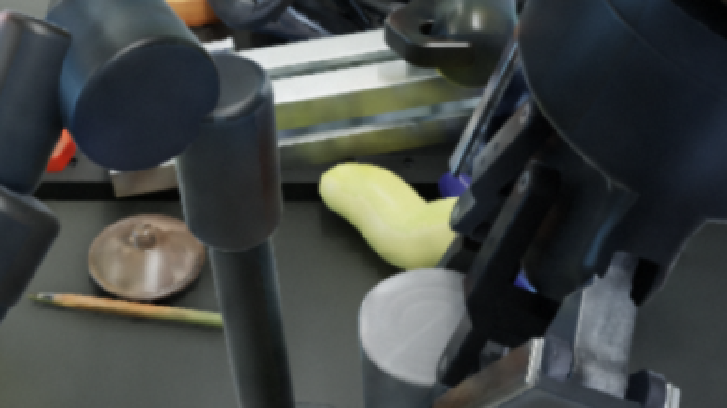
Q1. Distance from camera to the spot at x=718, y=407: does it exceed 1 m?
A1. No.

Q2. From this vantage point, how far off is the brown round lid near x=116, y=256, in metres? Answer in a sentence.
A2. The camera is 0.51 m from the brown round lid near x=116, y=256.

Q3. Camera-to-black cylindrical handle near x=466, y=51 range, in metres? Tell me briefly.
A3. 0.49 m from the camera.

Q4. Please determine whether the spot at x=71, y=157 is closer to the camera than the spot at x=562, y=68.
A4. No.

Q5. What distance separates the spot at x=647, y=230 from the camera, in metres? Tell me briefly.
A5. Around 0.27 m.

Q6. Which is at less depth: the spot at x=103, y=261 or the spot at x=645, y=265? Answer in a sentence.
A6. That's the spot at x=645, y=265.

